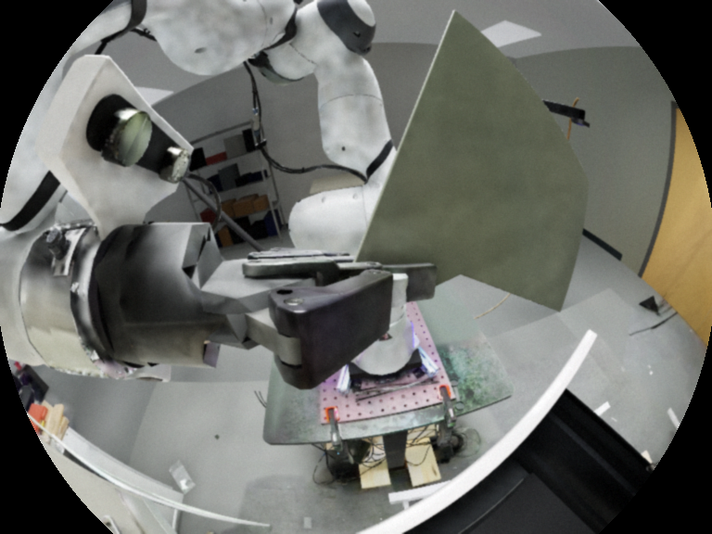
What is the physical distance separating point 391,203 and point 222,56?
239 mm

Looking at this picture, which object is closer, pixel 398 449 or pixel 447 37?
pixel 447 37

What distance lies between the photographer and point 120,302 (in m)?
0.065

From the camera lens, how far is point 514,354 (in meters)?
1.419

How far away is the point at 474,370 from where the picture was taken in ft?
1.736

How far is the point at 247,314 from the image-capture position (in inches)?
3.06

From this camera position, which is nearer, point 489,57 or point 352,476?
point 489,57

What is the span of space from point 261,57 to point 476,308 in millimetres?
2086

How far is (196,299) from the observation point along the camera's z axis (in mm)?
76

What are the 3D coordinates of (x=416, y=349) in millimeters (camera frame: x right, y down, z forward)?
(145, 198, 559)

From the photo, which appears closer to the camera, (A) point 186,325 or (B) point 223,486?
(A) point 186,325

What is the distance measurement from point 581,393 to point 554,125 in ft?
5.863

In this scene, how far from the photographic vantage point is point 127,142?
0.054 meters

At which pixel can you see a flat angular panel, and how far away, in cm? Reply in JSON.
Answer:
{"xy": [469, 216], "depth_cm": 15.4}

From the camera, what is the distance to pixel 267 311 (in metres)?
0.082

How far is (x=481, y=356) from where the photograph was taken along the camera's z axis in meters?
0.558

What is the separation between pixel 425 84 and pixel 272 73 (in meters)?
0.324

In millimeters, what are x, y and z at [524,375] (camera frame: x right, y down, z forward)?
(1107, 711, 1267)
